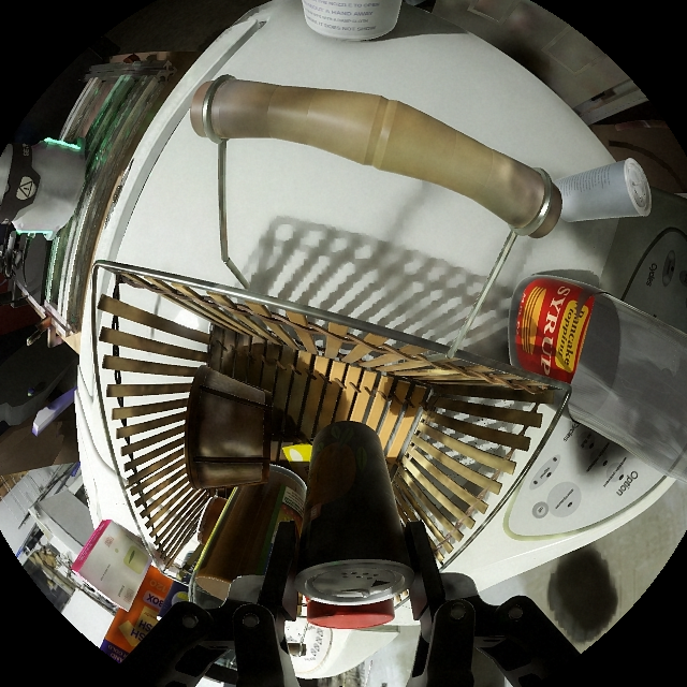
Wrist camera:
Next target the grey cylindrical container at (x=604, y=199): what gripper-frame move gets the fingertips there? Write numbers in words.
one hundred eighty-one millimetres right / one hundred sixty-eight millimetres up / sixty-two millimetres forward
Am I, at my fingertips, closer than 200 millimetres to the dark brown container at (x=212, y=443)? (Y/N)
Y
